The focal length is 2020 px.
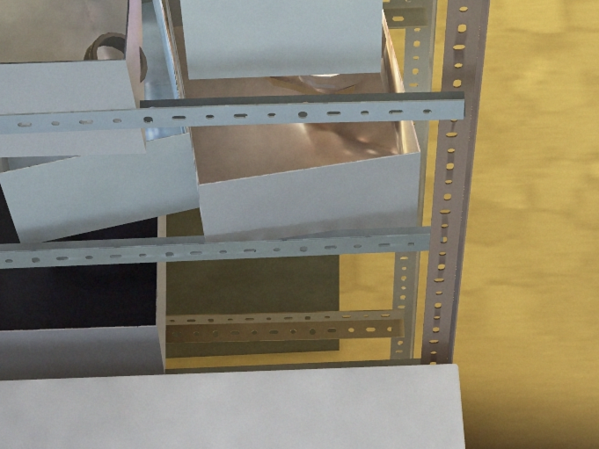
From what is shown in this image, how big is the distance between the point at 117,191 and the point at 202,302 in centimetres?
88.2

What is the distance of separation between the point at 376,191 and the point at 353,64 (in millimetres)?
217

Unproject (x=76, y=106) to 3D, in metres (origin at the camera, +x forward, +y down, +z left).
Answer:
(1.623, -0.095, 0.179)

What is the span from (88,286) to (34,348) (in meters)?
0.149

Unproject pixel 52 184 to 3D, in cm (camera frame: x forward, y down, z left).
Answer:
(184.8, -3.6, 22.6)

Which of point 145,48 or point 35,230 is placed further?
point 145,48

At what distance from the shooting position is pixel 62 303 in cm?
220.4

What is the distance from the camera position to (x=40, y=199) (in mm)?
1864

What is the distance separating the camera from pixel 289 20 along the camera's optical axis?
1.627m

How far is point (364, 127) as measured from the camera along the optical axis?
1.995 meters

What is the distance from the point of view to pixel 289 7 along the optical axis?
5.290ft

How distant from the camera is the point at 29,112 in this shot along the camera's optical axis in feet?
5.348

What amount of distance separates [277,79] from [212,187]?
194 mm

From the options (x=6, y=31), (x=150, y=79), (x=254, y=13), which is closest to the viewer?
(x=254, y=13)

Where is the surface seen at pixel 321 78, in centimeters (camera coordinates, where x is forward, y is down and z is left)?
(191.5, -13.8, -2.1)

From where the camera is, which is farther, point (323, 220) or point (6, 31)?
point (323, 220)

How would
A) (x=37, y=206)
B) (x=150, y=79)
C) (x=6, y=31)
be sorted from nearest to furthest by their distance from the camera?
1. (x=6, y=31)
2. (x=37, y=206)
3. (x=150, y=79)

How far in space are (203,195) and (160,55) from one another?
0.255m

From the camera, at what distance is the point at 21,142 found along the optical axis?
167.4 centimetres

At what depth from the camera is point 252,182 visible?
5.969 feet

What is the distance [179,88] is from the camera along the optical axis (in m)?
1.867

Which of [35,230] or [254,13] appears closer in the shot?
[254,13]

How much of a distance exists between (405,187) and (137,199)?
9.95 inches
